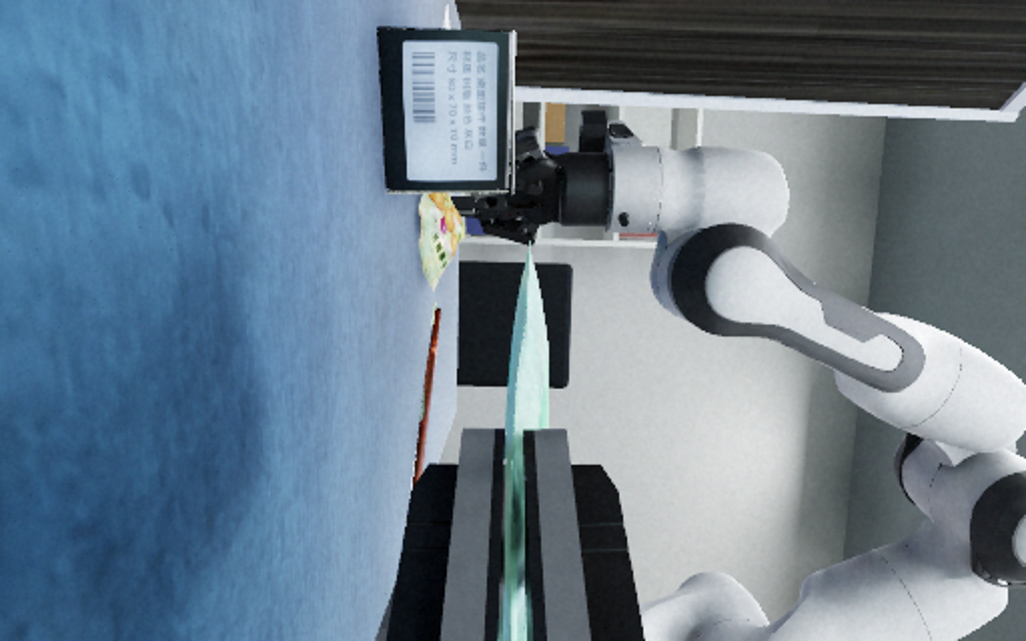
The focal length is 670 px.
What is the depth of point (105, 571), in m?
0.145
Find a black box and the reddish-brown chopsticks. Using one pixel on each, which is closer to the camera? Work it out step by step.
Black box: pixel (441, 143), depth ~ 42.6 cm
Reddish-brown chopsticks: pixel (425, 389), depth ~ 65.6 cm
Depths: 42.6 < 65.6
Closer to the camera: black box
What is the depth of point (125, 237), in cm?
15.0
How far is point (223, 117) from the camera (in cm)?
19.8
